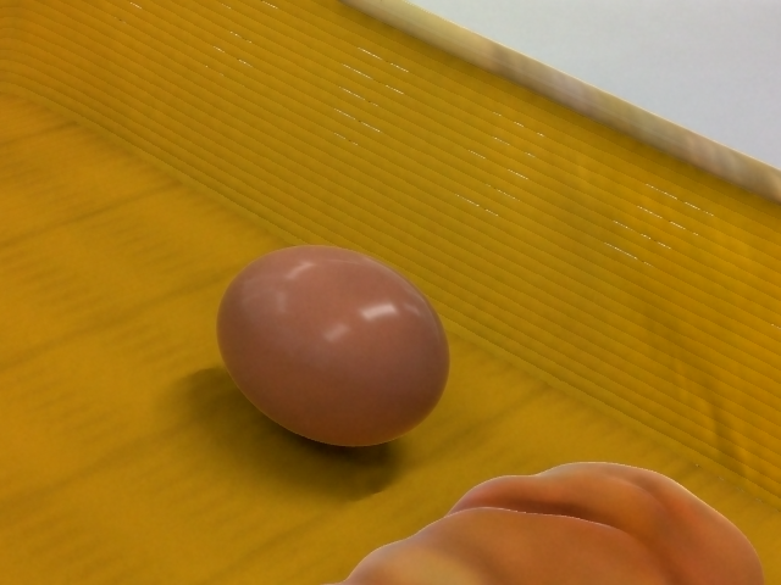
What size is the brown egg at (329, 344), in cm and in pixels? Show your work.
Physical size ~ 5.6 cm
Opposite edges: (218, 307), (446, 383)
Apparent size = sqrt((446 - 218)**2 + (383 - 307)**2) = 240 px
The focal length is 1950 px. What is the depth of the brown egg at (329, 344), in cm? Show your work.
Depth = focal length * physical size / apparent size = 1950 * 5.6 / 240 = 45.5 cm
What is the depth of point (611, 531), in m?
0.376
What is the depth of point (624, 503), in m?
0.384
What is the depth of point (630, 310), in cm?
49.8
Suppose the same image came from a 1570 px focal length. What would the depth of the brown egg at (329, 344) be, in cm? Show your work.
Depth = focal length * physical size / apparent size = 1570 * 5.6 / 240 = 36.6 cm
